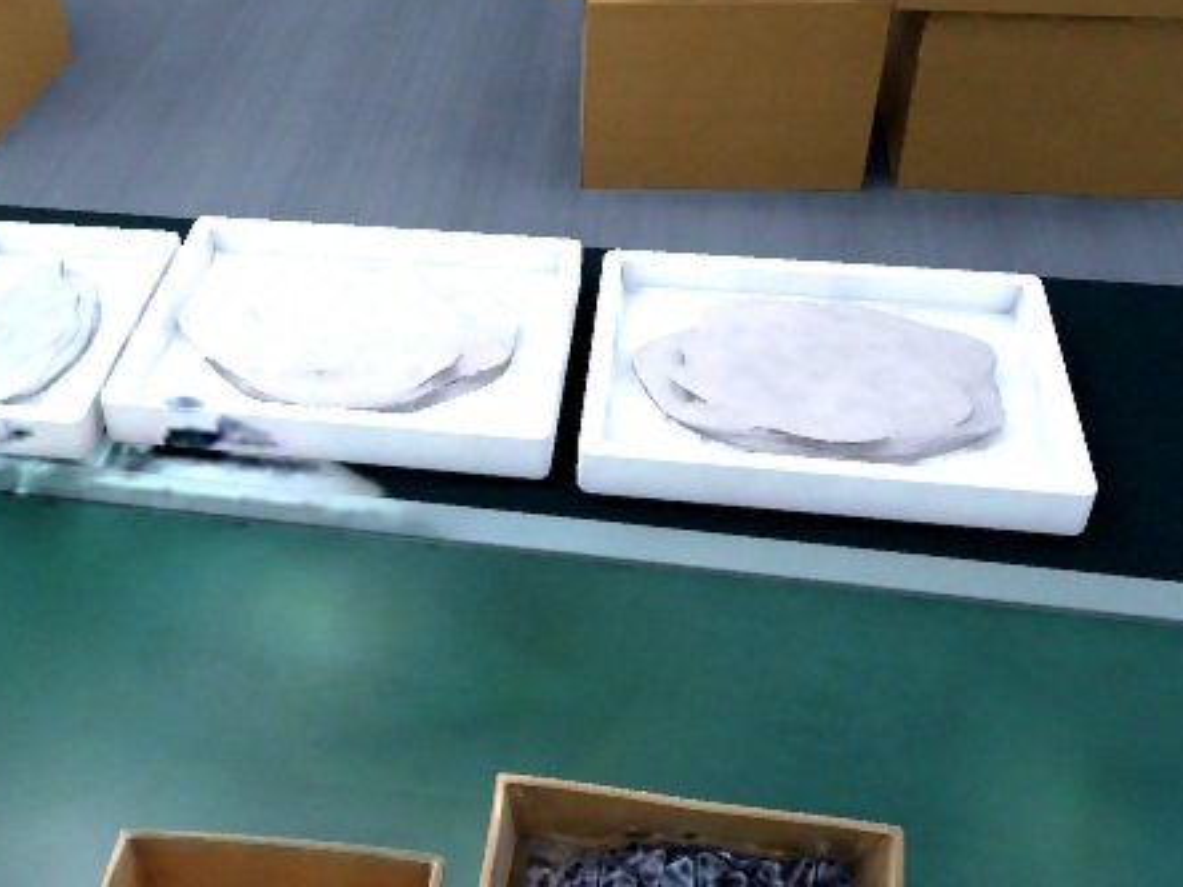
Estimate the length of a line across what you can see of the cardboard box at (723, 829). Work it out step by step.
Actual size ≈ 21.9 cm
Endpoints: (490, 829), (902, 829)
Size in pixels = 902 − 490 = 412 px
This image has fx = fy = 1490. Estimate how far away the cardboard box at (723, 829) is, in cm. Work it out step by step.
Depth = focal length × actual size ÷ size in pixels = 1490 × 21.9 ÷ 412 = 79.2 cm
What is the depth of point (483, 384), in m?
1.303
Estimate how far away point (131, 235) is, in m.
1.470
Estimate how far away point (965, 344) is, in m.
1.286
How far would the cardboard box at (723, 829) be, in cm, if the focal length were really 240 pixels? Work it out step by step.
Depth = focal length × actual size ÷ size in pixels = 240 × 21.9 ÷ 412 = 12.8 cm
